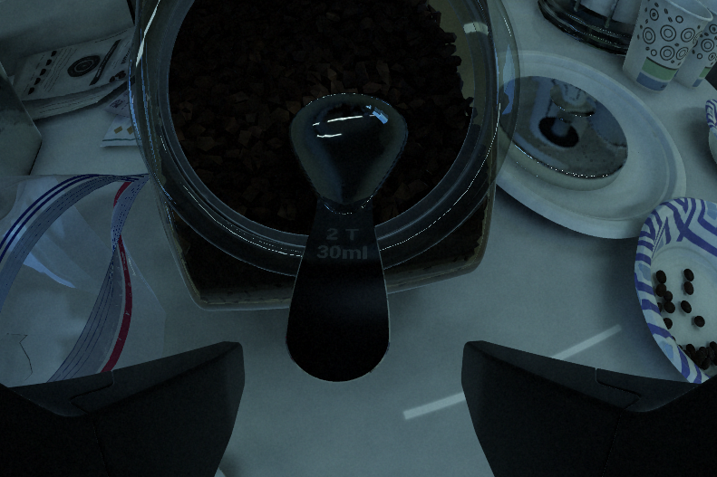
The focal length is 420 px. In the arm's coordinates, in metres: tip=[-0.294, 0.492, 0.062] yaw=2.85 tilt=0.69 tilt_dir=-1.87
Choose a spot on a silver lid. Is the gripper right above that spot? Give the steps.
Silver lid: at (556, 142)
Going straight down, the gripper lands at: (348, 430)
Error right in the picture ≈ 0.161 m
Error up in the picture ≈ 0.191 m
Picture right, in the arm's axes = (cos(yaw), sin(yaw)) = (cos(2.85), sin(2.85)) = (-0.958, 0.287)
Picture up, in the arm's axes = (-sin(yaw), cos(yaw)) = (-0.287, -0.958)
Move = error right · picture right + error up · picture up = 0.161 · (-0.958, 0.287) + 0.191 · (-0.287, -0.958) = (-0.209, -0.137) m
Target = tip + move = (-0.294, 0.492) + (-0.209, -0.137) = (-0.503, 0.355) m
Length of the move = √((-0.209)² + (-0.137)²) = 0.250 m
Lined up (within 0.02 m)? 0.250 ≥ 0.02, so no
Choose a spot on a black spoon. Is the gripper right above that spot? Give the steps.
Black spoon: at (353, 309)
Going straight down, the gripper lands at: (348, 430)
Error right in the picture ≈ 0.000 m
Error up in the picture ≈ 0.021 m
Picture right, in the arm's axes = (cos(yaw), sin(yaw)) = (cos(2.85), sin(2.85)) = (-0.958, 0.287)
Picture up, in the arm's axes = (-sin(yaw), cos(yaw)) = (-0.287, -0.958)
Move = error right · picture right + error up · picture up = 0.000 · (-0.958, 0.287) + 0.021 · (-0.287, -0.958) = (-0.006, -0.020) m
Target = tip + move = (-0.294, 0.492) + (-0.006, -0.020) = (-0.300, 0.472) m
Length of the move = √((-0.006)² + (-0.020)²) = 0.021 m
Lined up (within 0.02 m)? 0.021 ≥ 0.02, so no
